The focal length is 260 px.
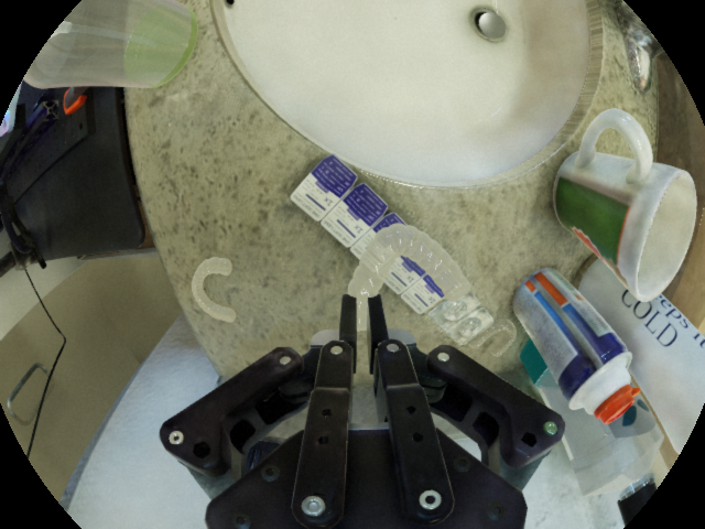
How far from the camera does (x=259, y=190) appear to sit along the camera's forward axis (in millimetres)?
184

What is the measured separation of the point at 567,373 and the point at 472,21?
0.40 m

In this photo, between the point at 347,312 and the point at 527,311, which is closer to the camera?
the point at 347,312

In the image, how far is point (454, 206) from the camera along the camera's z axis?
184 millimetres

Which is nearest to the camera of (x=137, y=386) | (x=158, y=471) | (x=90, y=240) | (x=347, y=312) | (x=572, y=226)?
(x=347, y=312)

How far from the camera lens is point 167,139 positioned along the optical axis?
0.16 metres

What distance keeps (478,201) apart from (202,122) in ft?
0.73

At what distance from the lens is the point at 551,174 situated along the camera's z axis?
0.16 metres

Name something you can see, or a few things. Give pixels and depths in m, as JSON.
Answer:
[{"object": "dental retainer", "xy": [422, 250], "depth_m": 0.123}, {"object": "red capped bottle", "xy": [593, 363], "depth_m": 0.113}, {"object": "blister strip", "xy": [339, 180], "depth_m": 0.173}]

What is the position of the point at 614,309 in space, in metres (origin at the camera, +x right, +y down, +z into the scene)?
(0.234, 0.040, 0.147)

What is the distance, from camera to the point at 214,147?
167 millimetres

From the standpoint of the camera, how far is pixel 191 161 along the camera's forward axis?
172 mm

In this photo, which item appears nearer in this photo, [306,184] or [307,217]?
[306,184]

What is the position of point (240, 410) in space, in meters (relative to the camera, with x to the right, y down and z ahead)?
(-0.035, 0.046, 0.068)

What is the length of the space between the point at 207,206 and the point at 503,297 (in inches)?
11.07

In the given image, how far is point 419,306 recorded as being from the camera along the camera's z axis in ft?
0.72

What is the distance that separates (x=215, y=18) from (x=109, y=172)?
18.8 cm

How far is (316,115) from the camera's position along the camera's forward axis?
20.9 cm
